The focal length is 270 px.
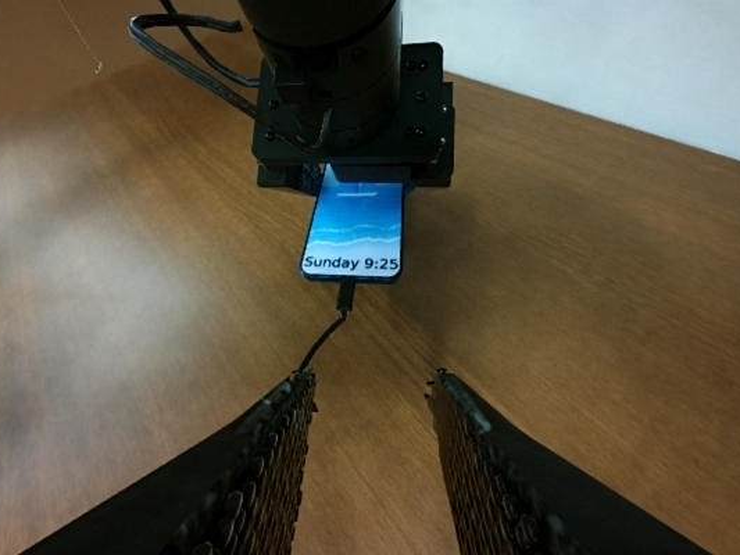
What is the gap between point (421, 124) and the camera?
0.14 m

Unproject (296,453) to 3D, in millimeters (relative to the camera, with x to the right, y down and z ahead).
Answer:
(-20, 46, 70)

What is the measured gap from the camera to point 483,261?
0.26m

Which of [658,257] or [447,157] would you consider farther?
[658,257]

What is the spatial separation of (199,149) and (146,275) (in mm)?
228

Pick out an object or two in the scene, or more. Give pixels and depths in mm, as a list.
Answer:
- black cable connector [343, 299]: 182 mm

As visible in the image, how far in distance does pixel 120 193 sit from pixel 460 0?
1.796ft

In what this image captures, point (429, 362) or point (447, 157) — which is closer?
point (447, 157)

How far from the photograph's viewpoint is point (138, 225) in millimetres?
317

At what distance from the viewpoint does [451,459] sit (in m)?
0.07

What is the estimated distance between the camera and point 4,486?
0.600 ft

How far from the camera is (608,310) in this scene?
0.23 metres

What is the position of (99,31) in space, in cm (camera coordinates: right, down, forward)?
(-57.1, -51.9, 53.8)

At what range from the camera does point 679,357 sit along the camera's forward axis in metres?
0.21

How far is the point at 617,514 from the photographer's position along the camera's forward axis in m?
0.04

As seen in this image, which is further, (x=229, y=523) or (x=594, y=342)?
(x=594, y=342)

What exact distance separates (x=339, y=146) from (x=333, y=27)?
0.06m

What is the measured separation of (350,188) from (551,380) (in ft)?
0.71
